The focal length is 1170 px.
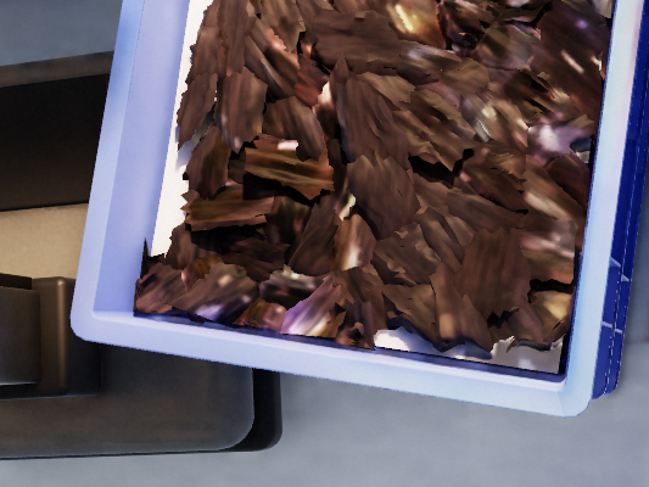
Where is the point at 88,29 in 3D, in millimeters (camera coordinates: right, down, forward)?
(-324, -293, 1615)

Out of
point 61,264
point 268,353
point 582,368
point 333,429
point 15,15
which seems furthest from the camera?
point 15,15

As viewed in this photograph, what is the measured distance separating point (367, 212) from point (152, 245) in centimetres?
19.1

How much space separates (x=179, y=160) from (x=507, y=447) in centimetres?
60.4

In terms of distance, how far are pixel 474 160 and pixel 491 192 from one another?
0.032 meters

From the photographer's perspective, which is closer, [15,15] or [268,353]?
[268,353]

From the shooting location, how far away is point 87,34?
1615 mm

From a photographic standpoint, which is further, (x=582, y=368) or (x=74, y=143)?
(x=74, y=143)

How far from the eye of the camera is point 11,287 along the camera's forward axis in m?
1.221

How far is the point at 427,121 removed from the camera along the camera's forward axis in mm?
953

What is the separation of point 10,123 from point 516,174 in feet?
2.311

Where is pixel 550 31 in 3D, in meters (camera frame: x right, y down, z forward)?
(0.181, -0.169, 0.933)

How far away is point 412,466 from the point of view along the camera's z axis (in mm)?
1426

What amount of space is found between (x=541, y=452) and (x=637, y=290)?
22.2cm

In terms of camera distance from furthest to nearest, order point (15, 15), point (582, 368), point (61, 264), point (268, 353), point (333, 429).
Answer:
point (15, 15), point (333, 429), point (61, 264), point (268, 353), point (582, 368)

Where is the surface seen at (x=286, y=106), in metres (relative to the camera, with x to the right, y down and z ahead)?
(-0.032, -0.114, 0.981)

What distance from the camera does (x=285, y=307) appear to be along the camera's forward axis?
968 mm

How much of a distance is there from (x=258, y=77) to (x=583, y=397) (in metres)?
0.379

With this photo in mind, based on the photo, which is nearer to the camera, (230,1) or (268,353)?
(268,353)

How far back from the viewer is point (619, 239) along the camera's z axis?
3.856ft

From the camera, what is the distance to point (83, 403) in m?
1.334

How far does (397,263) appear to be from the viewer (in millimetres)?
942

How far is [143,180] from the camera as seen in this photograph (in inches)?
38.98
